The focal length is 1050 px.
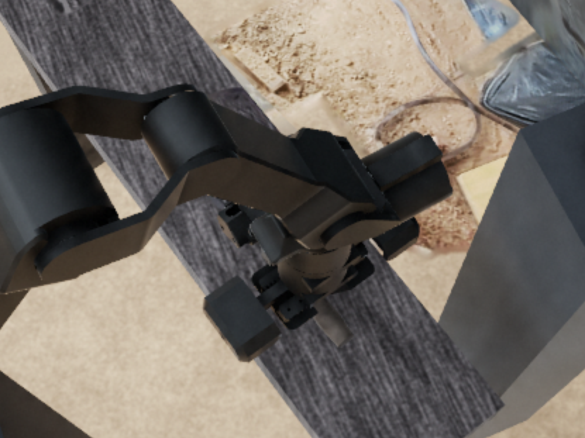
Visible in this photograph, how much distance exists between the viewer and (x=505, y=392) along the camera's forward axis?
1.25 metres

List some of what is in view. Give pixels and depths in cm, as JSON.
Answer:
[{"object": "thin grey cord", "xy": [453, 86], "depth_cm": 197.8}]

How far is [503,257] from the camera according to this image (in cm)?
104.3

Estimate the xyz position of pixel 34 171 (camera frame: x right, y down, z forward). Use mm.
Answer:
(-119, -22, 480)

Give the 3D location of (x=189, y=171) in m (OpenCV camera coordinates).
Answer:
(-0.051, -0.024, 0.517)

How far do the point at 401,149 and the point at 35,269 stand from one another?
1.118 ft

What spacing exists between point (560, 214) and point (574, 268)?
0.163 ft

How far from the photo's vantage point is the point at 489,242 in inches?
42.11

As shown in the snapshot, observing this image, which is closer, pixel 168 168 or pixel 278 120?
pixel 168 168

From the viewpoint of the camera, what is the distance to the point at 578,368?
1.34m

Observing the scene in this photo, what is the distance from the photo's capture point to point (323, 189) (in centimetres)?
65.8

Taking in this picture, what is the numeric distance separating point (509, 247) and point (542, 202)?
0.14m

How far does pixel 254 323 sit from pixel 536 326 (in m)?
0.33

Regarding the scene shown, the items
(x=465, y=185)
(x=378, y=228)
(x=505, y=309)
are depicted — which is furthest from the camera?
(x=465, y=185)

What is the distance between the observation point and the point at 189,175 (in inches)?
20.54

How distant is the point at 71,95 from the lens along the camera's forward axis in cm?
51.9

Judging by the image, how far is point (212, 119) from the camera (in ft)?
1.76

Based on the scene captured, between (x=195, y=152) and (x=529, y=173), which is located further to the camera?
(x=529, y=173)
